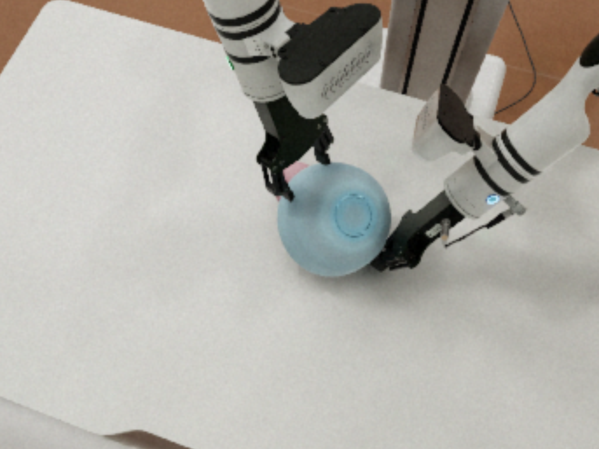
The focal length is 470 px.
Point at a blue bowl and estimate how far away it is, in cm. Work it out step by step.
Pixel: (332, 212)
Edge pixels: (334, 162), (334, 276)
Apparent size = 276 - 162 = 114 px
Physical size: about 13.9 cm
Depth = focal length * physical size / apparent size = 470 * 13.9 / 114 = 57.3 cm
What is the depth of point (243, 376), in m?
0.609
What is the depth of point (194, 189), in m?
0.684
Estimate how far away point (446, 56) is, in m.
0.920
